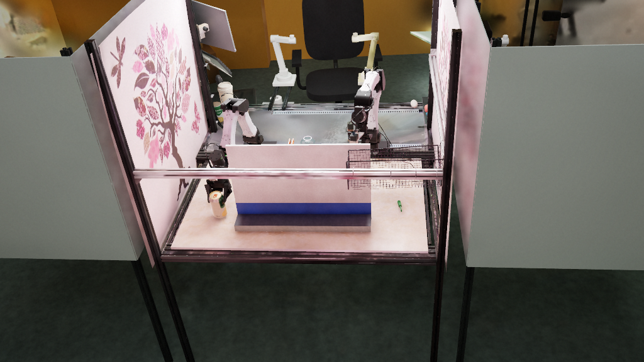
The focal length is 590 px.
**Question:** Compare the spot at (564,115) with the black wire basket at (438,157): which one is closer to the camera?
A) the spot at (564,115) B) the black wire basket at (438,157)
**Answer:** A

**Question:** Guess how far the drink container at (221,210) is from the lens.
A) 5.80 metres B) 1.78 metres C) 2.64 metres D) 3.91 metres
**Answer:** C

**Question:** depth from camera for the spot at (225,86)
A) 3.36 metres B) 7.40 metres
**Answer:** A

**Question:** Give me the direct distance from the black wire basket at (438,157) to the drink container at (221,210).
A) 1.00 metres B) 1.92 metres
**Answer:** A

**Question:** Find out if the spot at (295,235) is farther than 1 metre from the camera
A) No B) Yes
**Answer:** B

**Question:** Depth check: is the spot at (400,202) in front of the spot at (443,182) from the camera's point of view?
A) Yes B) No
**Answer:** B

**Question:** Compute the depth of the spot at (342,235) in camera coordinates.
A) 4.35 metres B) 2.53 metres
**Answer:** B

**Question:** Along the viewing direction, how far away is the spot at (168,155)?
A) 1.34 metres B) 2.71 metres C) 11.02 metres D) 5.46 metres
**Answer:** B

